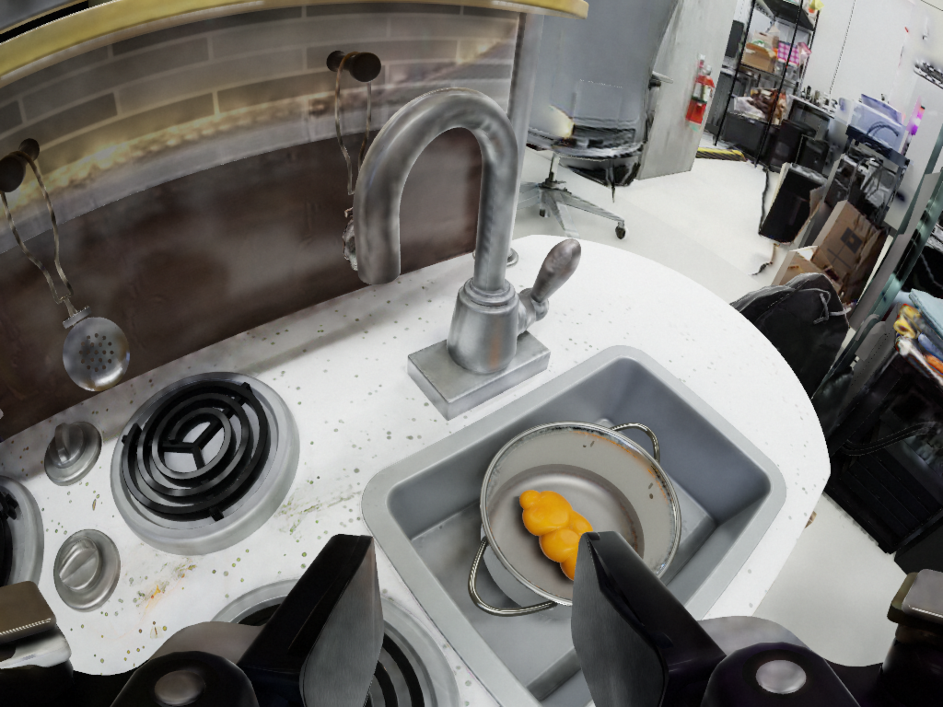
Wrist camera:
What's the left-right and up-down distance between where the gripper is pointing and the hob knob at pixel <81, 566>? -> 8.7 inches to the left, 3.3 inches down
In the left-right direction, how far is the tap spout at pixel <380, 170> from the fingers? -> 1.4 inches to the left
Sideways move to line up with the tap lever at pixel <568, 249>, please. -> 2.3 inches to the right
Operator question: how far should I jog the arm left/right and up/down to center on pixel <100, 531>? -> 8.8 inches to the left, 2.8 inches down
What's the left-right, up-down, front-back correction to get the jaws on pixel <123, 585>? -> 7.7 inches to the left, 3.7 inches down, 4.1 inches forward
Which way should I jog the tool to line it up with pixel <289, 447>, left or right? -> Left
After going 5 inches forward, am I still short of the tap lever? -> Yes
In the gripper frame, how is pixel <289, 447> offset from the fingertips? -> 4.3 inches to the left, 0.8 inches down, 7.0 inches forward
